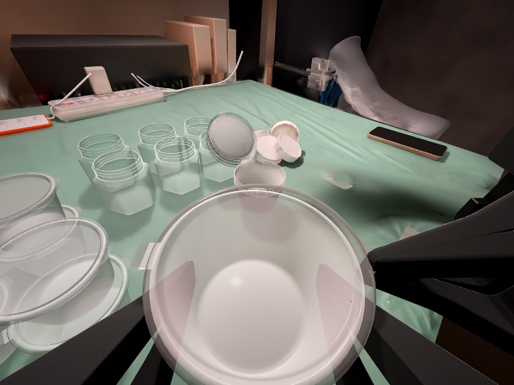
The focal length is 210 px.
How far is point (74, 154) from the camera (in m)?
0.384
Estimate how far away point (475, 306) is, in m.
0.075
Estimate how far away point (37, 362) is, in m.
0.044
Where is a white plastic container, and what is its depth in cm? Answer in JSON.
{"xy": [211, 317], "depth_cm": 5.9}
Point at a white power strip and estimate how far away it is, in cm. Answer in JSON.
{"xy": [61, 107], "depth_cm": 46.5}
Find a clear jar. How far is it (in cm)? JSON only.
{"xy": [180, 166], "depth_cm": 28.7}
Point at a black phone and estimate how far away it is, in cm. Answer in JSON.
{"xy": [409, 141], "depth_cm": 49.3}
